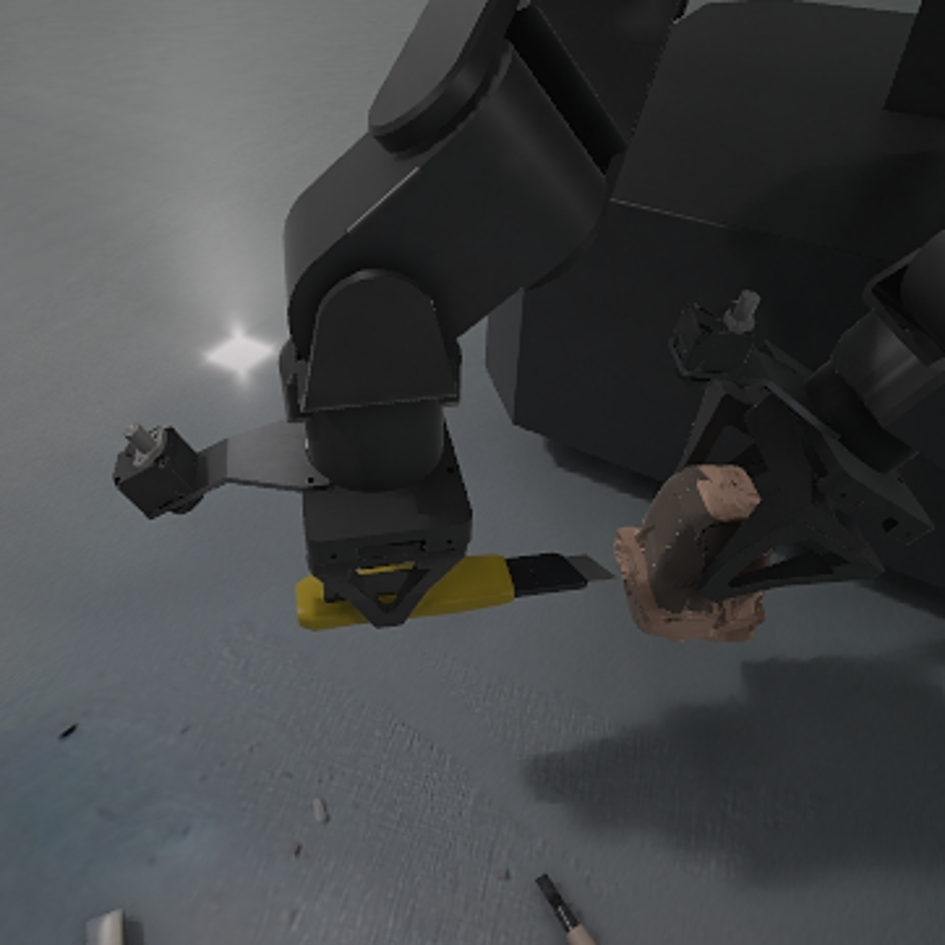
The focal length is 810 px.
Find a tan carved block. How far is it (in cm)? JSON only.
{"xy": [695, 507], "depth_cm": 40.6}
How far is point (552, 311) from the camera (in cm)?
58.4
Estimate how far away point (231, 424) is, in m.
0.746
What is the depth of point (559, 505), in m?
0.660
